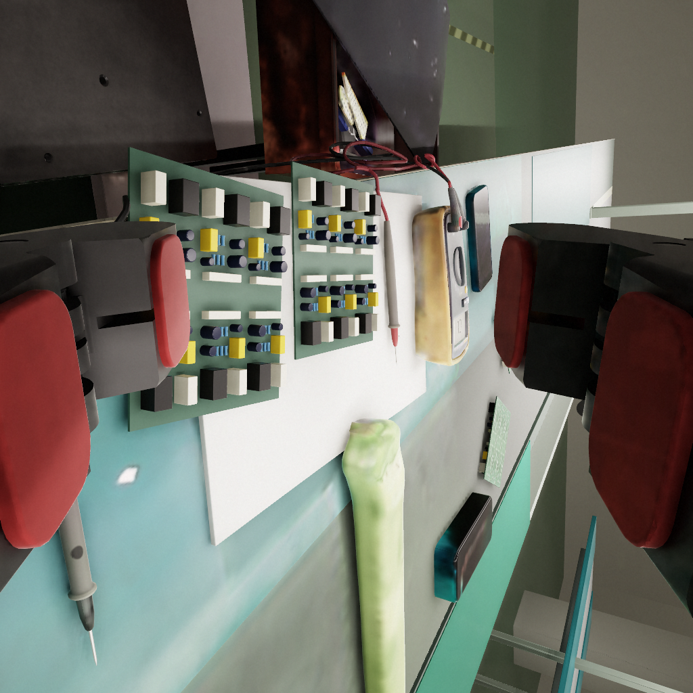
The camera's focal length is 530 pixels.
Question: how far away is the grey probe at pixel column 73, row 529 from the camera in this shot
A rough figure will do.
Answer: 25cm.

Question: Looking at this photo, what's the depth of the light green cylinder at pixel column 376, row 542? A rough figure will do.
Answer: 50cm.

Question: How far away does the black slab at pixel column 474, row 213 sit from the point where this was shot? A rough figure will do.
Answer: 75cm.

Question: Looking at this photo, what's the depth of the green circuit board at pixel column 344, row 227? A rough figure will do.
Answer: 45cm.

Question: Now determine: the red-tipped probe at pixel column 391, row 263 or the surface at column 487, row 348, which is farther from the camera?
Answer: The surface at column 487, row 348.

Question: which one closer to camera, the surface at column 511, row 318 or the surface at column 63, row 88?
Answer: The surface at column 511, row 318.

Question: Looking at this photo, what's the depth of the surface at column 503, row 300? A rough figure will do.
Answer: 15cm.

